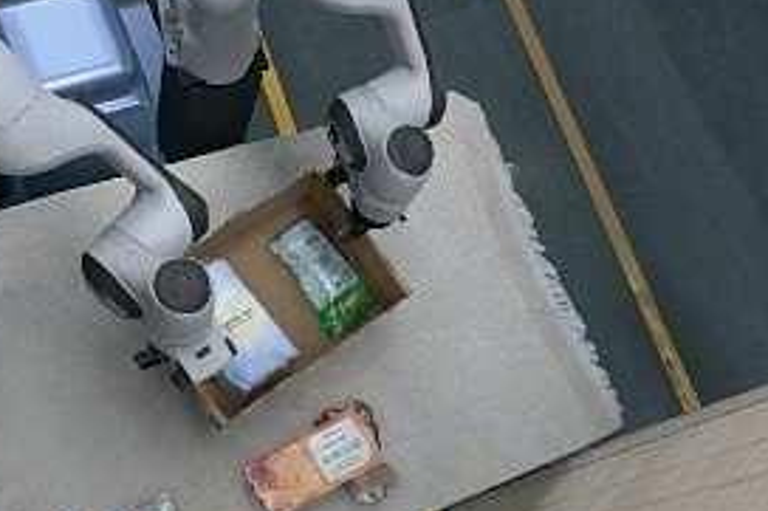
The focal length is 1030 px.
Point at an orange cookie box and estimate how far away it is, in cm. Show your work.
Position in the image: (345, 453)
Endpoints: (257, 495), (369, 433)
Apparent span = sqrt((369 - 257)^2 + (495 - 433)^2) = 128 px
Real span ≈ 20.1 cm
Distance = focal length * real span / apparent span = 1030 * 20.1 / 128 = 161.7 cm
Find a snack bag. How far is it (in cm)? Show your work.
Position in the image: (317, 269)
Endpoints: (288, 226), (355, 323)
Apparent span = sqrt((355 - 288)^2 + (323 - 226)^2) = 118 px
Real span ≈ 20.1 cm
Distance = focal length * real span / apparent span = 1030 * 20.1 / 118 = 175.4 cm
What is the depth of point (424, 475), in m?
1.73
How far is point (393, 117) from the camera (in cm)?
144.4
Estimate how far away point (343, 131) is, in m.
1.43
